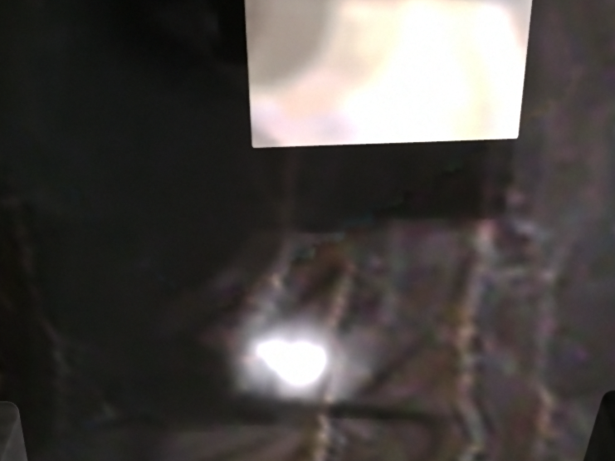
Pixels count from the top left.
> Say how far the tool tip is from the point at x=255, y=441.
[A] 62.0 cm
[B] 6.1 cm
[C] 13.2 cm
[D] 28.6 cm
C
